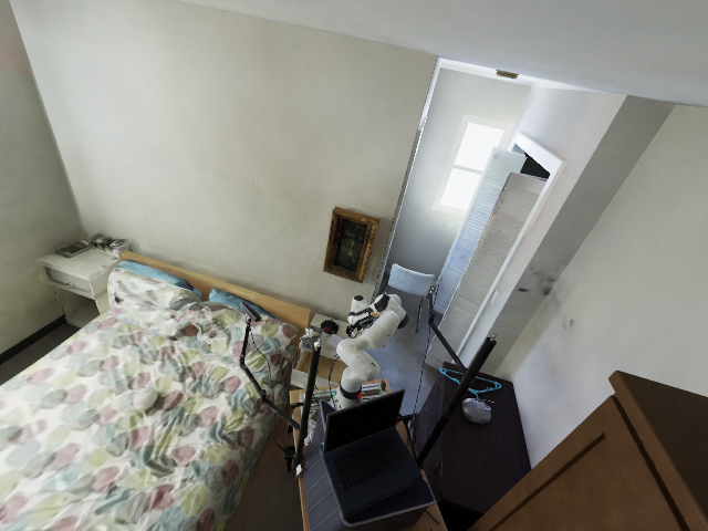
Prompt: What's the z-distance of the patterned pillow seen at (126, 297) from the camera?
Response: Approximately 7.7 ft

Prompt: does the camera sit more than 8 ft from the spot at pixel (27, 528)
Response: No

Prompt: Give me the depth of the spot at pixel (74, 482).
Response: Approximately 5.1 ft

Prompt: Tell me the distance from the camera to the spot at pixel (166, 386).
Response: Approximately 6.7 ft

Prompt: Guess how far the spot at pixel (461, 500) is from the lens.
Response: Approximately 4.8 ft

Prompt: Distance from the spot at pixel (166, 386) to the spot at pixel (266, 450)?
Response: Approximately 2.7 ft

Prompt: Depth estimate for the spot at pixel (21, 412), please.
Response: Approximately 5.7 ft

Prompt: Between the spot at pixel (83, 505) and the spot at pixel (266, 450), which is at greater depth?
Response: The spot at pixel (266, 450)

